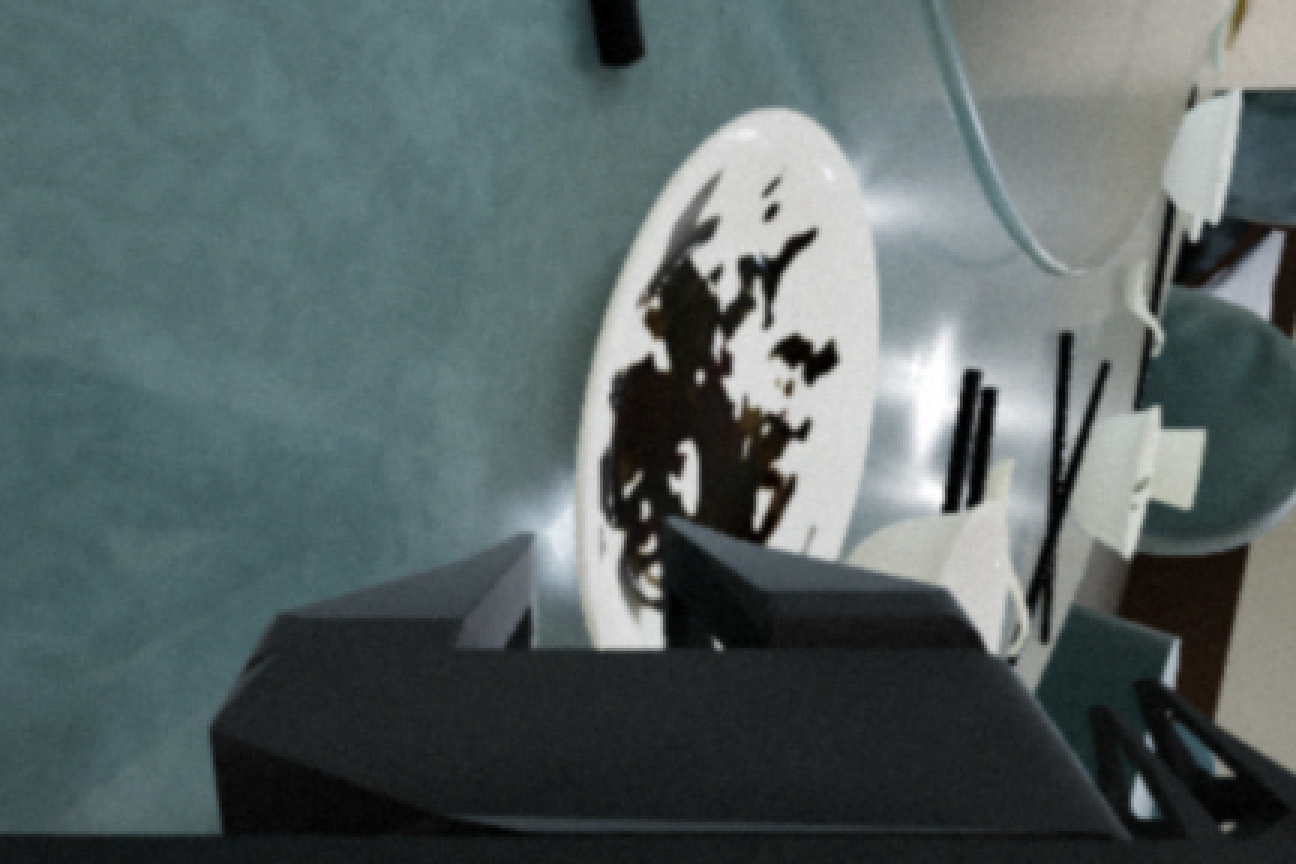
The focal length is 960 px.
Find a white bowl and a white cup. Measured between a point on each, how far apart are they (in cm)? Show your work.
White bowl: pixel (1192, 154), depth ≈ 81.6 cm
White cup: pixel (1168, 457), depth ≈ 77.2 cm
Gap across the image ≈ 26.2 cm
Depth gap = 81.6 - 77.2 = 4.4 cm
Distance = sqrt(gap across the image^2 + depth gap^2) = sqrt(26.2^2 + 4.4^2) = 26.6 cm
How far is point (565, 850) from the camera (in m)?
0.06
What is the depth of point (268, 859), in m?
0.06
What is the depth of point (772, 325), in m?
0.25
